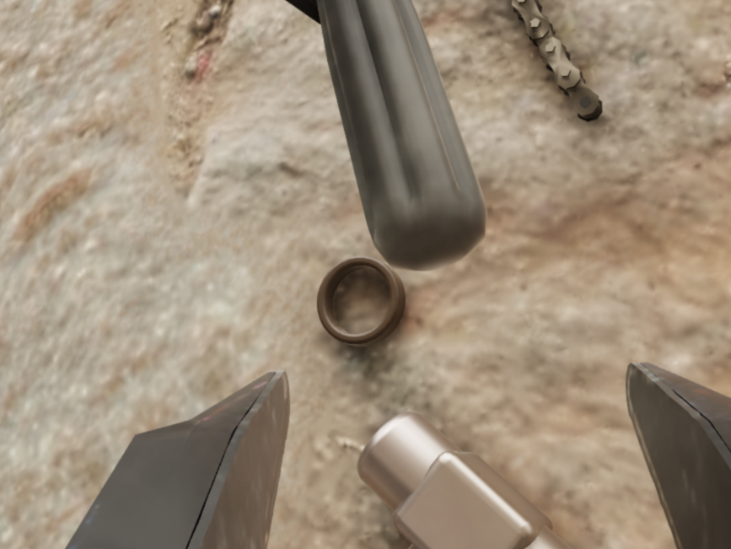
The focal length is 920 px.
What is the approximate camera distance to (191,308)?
364mm

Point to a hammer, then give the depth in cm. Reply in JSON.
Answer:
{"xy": [440, 516], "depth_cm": 27.3}

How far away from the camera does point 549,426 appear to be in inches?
11.69

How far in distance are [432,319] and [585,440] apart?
0.07 meters

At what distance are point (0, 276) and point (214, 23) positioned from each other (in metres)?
0.15

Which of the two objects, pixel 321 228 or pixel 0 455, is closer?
pixel 321 228

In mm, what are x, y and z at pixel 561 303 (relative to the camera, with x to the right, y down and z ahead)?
(65, 10, 304)

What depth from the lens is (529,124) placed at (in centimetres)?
32.2

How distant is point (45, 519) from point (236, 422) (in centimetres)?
30.4

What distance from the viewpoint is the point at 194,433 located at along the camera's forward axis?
10.3 cm

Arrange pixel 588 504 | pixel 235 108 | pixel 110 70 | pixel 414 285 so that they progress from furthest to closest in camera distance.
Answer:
pixel 110 70 → pixel 235 108 → pixel 414 285 → pixel 588 504

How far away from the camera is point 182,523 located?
0.09 m

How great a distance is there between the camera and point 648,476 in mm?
282

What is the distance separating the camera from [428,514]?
0.902 ft

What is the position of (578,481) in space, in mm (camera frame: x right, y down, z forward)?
(68, 66, 290)

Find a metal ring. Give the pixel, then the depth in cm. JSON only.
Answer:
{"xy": [339, 276], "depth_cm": 33.2}

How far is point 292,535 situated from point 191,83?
7.51 inches

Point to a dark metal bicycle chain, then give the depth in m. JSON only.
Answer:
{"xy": [524, 5], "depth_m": 0.321}

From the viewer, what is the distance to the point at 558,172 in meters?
0.31

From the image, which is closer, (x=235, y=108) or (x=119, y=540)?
(x=119, y=540)
